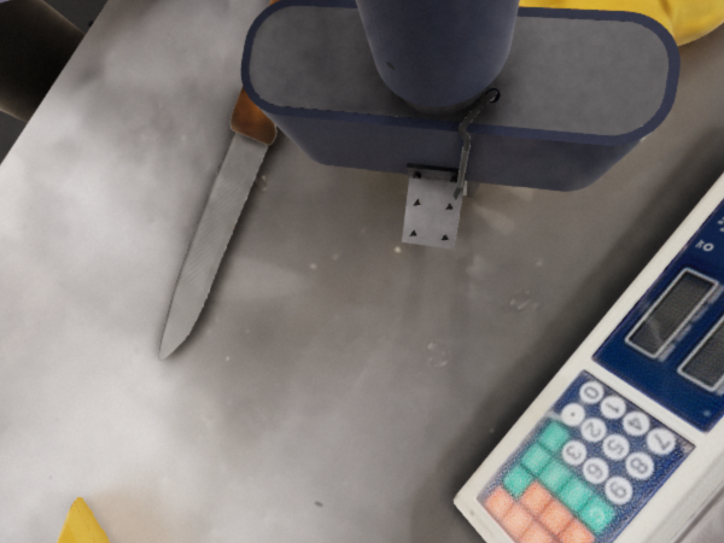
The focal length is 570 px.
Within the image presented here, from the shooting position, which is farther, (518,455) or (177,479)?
(177,479)

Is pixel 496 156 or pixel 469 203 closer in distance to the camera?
pixel 496 156

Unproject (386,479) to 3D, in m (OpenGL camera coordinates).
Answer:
(0.017, -0.147, -0.403)

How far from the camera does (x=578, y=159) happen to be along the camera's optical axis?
0.232 metres

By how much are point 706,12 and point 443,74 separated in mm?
268

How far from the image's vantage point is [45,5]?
28.93 inches

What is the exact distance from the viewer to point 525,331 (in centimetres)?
39.8

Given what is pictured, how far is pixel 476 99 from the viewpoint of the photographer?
0.218 metres

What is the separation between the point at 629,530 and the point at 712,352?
10.5 centimetres

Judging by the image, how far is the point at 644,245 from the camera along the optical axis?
392 mm

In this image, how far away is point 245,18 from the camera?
447 millimetres

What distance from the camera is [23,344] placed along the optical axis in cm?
45.4

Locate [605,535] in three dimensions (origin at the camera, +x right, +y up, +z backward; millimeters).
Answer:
(129, -141, -309)

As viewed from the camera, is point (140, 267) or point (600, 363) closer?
point (600, 363)

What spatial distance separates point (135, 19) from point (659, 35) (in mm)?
399

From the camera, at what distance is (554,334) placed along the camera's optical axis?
39.5 cm

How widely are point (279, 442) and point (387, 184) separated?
0.205m
